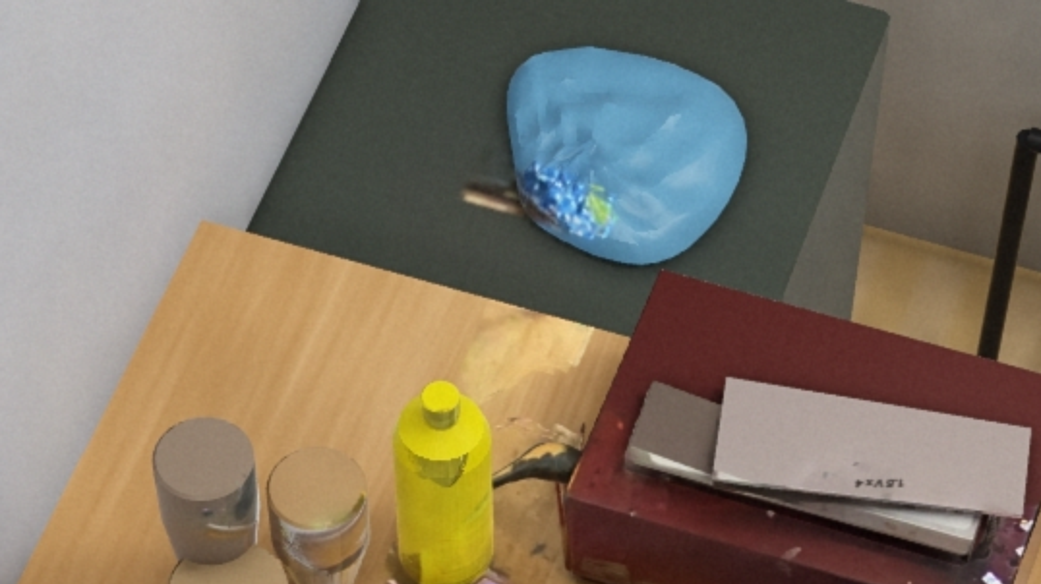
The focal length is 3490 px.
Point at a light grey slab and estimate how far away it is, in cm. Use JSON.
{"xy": [892, 451], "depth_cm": 201.6}
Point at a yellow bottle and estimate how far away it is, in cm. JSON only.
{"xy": [424, 476], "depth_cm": 198.4}
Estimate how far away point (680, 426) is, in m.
2.03
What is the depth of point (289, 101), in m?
2.34
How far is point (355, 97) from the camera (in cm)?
239.5
